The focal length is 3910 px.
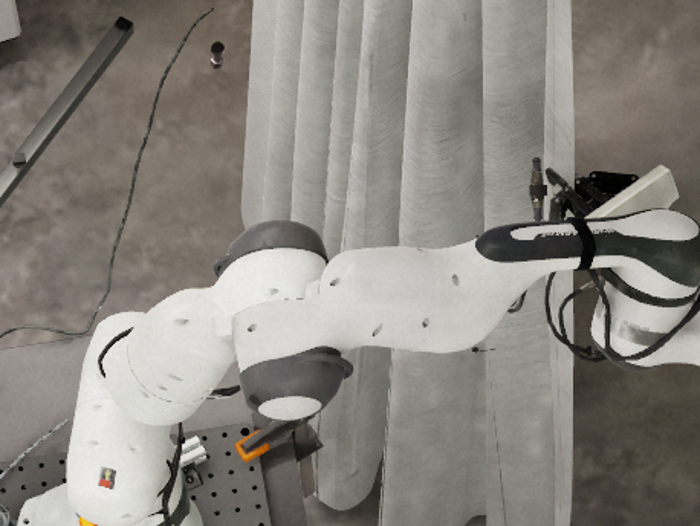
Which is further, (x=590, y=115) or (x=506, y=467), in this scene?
(x=590, y=115)

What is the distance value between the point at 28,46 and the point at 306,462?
1.475 metres

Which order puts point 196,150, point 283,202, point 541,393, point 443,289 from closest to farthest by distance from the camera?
1. point 443,289
2. point 541,393
3. point 283,202
4. point 196,150

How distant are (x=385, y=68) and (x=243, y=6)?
1.637 meters

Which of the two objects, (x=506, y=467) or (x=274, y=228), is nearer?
(x=274, y=228)

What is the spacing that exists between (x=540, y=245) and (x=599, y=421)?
69.29 inches

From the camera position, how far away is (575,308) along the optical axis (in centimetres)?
596.1

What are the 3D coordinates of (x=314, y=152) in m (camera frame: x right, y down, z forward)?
(-0.046, -0.143, 5.059)

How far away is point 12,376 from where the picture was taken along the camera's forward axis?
4876 millimetres

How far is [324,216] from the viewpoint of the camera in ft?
17.067

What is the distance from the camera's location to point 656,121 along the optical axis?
610.0 cm

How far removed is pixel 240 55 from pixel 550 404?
46.07 inches

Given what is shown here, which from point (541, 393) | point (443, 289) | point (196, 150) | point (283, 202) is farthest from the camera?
point (196, 150)

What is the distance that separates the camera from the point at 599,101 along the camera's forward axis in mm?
6119

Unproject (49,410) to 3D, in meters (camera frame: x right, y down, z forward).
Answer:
(-0.372, 0.183, 4.854)

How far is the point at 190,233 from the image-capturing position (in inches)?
237.87

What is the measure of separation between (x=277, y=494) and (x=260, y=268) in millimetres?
682

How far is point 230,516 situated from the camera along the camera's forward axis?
4.766 m

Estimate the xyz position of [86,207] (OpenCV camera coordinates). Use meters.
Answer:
(-0.408, -0.086, 6.069)

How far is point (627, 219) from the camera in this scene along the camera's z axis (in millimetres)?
4200

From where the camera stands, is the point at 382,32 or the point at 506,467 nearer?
the point at 382,32

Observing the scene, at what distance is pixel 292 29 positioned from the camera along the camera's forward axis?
16.641ft

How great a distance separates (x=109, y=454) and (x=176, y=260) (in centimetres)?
167.9
